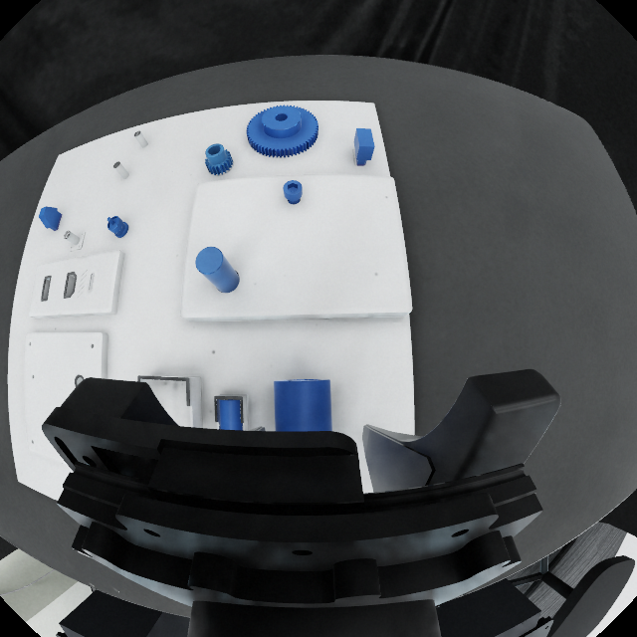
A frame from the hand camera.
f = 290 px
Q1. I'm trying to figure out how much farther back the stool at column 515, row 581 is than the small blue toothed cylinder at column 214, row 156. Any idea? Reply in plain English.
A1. From the camera, the stool at column 515, row 581 is more distant than the small blue toothed cylinder at column 214, row 156 by 19 in.

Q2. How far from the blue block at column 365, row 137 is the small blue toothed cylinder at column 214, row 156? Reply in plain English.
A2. The distance from the small blue toothed cylinder at column 214, row 156 to the blue block at column 365, row 137 is 5 in.

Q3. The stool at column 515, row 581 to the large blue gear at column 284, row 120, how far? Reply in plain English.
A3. The stool at column 515, row 581 and the large blue gear at column 284, row 120 are 64 in apart.

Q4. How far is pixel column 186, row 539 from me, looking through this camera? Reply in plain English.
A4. The distance from the camera to pixel column 186, row 539 comes out to 1 in.

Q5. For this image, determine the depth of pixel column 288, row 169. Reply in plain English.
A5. Measured from the camera, pixel column 288, row 169 is 8 in away.

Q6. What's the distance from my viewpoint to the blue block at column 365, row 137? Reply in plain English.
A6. From where the picture was taken, the blue block at column 365, row 137 is about 7 in away.

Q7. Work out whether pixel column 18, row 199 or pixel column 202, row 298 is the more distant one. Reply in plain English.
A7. Between pixel column 18, row 199 and pixel column 202, row 298, the greater distance from the camera belongs to pixel column 18, row 199.

